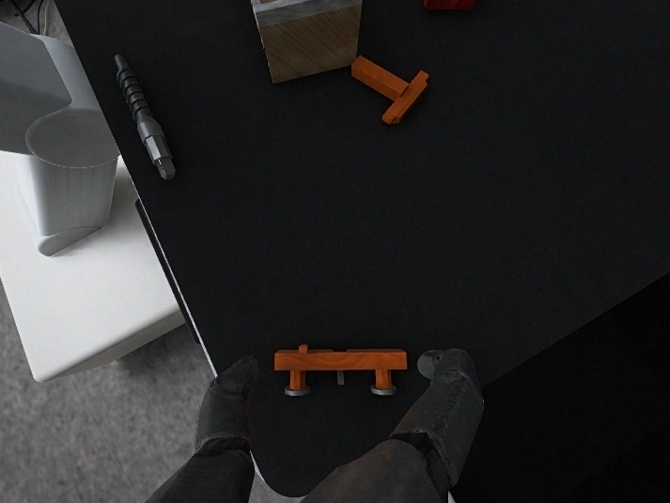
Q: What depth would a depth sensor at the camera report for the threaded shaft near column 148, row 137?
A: approx. 0.224 metres
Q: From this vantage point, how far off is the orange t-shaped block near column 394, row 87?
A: approx. 0.235 metres
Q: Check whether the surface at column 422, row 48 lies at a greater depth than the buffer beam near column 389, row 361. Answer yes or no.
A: yes
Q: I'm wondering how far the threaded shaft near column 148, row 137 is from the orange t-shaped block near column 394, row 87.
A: approx. 0.202 metres
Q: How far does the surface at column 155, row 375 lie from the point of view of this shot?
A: approx. 0.839 metres
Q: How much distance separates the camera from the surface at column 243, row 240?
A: approx. 0.227 metres
